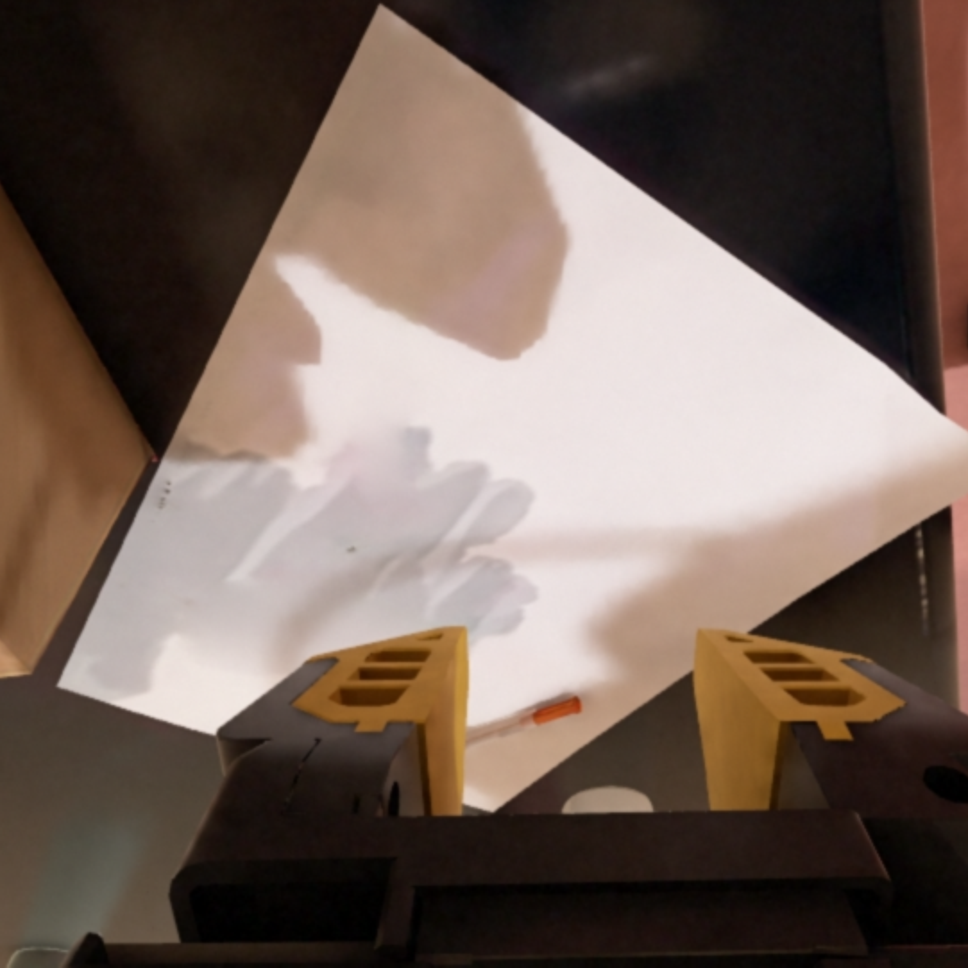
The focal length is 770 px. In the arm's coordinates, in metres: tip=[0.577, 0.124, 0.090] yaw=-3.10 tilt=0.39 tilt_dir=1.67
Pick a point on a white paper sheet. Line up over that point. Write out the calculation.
White paper sheet: at (462, 251)
Going straight down, the gripper lands at: (565, 419)
Error right in the picture: about -0.026 m
Error up in the picture: about 0.054 m
Picture right, in the arm's axes = (cos(yaw), sin(yaw)) = (cos(-3.10), sin(-3.10)) = (-0.999, -0.042)
Picture up, in the arm's axes = (-sin(yaw), cos(yaw)) = (0.042, -0.999)
Move = error right * picture right + error up * picture up = -0.026 * (-0.999, -0.042) + 0.054 * (0.042, -0.999) = (0.028, -0.053) m
New position = tip + move = (0.577, 0.124) + (0.028, -0.053) = (0.605, 0.071) m
Length of the move = sqrt(0.028^2 + (-0.053)^2) = 0.060 m
Already lined up (within 0.02 m)? 0.060 >= 0.02, so no
